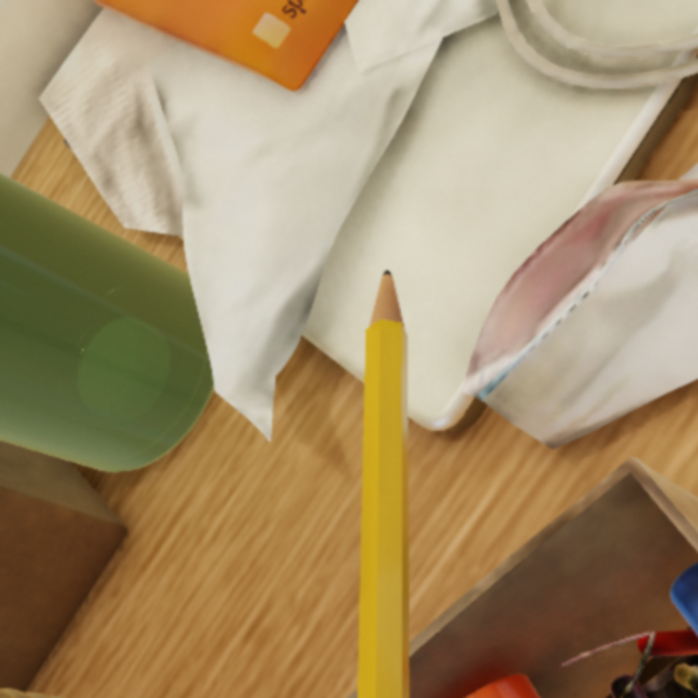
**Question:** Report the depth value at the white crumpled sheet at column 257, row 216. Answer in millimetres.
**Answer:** about 426 mm

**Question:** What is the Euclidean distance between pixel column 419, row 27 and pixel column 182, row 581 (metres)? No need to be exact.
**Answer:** about 0.23 m

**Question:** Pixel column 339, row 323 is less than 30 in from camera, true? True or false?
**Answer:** true

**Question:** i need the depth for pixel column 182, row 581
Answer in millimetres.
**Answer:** about 433 mm

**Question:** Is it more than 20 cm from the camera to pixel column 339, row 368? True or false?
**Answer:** true

